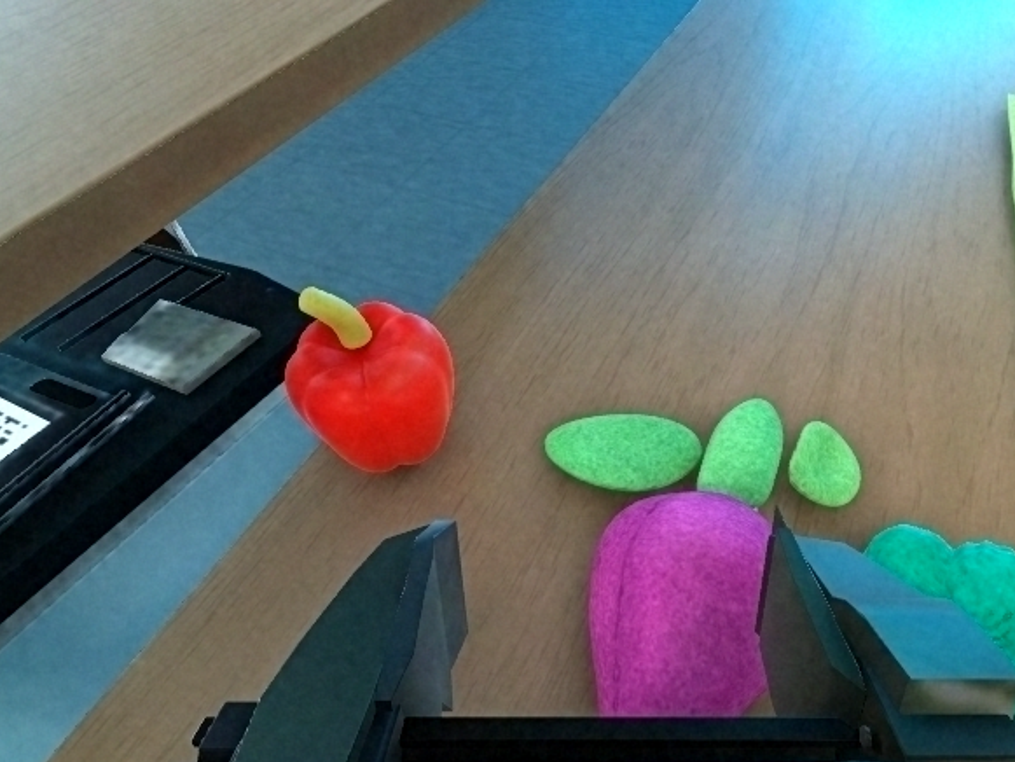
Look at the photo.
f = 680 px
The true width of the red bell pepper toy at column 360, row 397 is 4.7 centimetres.
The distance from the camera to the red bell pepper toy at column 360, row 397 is 18.1 centimetres.
